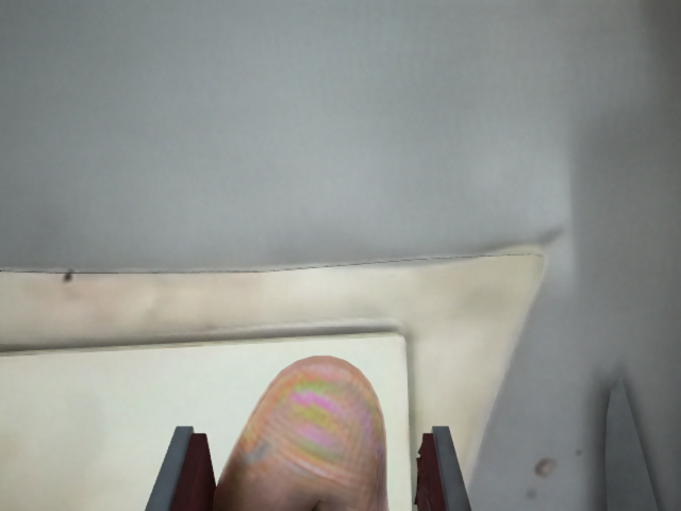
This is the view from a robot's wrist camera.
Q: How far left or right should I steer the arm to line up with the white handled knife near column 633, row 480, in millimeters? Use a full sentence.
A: Measured sideways from the fingers, the position of the white handled knife near column 633, row 480 is 135 mm to the right.
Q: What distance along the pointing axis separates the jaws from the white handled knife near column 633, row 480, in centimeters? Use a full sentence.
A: Projected onto the approach axis, the distance from the fingertips to the white handled knife near column 633, row 480 comes to 7.7 cm.
